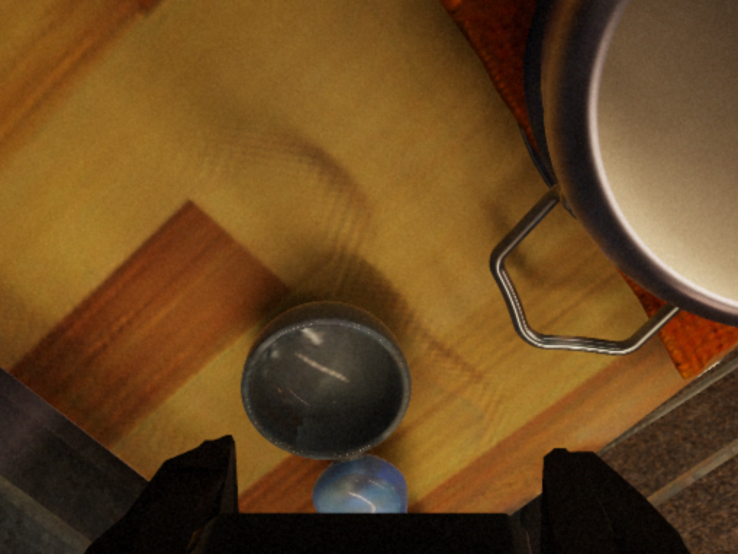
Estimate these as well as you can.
Which one is closer to the lens, the point at (661, 125) or the grey scoop located at (315, 357), in this image?
point at (661, 125)

Estimate the distance that separates the grey scoop located at (315, 357) and the point at (696, 105). Use inches. Just the number.
4.1

Could you figure out which of the point at (402, 215) and the point at (696, 105) is farther away?
point at (402, 215)

Let me know the depth of the point at (358, 286). Use inches. Just the number.
8.3

How much distance separates the camera from the point at (67, 81) in inches? Just the number.
7.7

